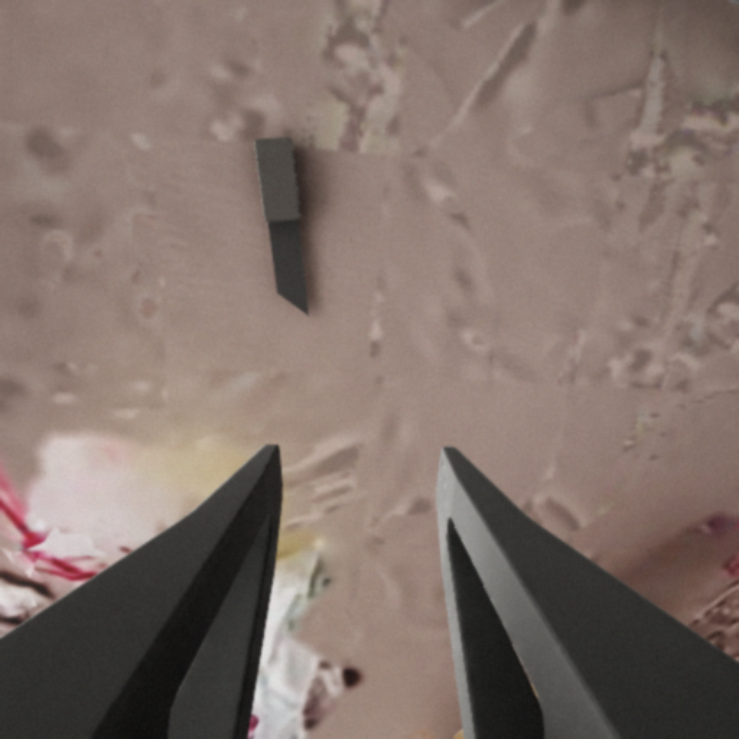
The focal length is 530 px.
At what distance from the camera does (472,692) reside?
86 mm

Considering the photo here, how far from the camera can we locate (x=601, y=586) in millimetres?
61

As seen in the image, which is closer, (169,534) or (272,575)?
(169,534)

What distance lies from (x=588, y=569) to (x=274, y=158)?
18.0 cm

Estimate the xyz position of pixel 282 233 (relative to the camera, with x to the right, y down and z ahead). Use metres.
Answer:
(-0.035, -0.055, 0.211)

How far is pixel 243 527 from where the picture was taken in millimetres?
80

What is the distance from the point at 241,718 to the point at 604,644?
62mm

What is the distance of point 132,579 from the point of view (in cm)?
6.0

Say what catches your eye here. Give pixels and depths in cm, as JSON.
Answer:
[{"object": "small dark blade", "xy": [285, 181], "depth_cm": 20.1}]

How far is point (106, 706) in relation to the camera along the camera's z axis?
43 millimetres

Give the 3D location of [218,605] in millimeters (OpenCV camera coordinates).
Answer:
(-20, 31, 70)

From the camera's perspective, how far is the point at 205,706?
0.276 ft

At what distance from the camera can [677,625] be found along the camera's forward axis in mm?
54

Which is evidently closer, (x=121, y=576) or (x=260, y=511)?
(x=121, y=576)

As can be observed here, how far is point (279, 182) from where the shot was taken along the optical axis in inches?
7.91

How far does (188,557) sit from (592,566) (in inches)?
1.96

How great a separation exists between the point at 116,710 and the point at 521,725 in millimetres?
67

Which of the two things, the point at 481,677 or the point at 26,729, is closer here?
the point at 26,729
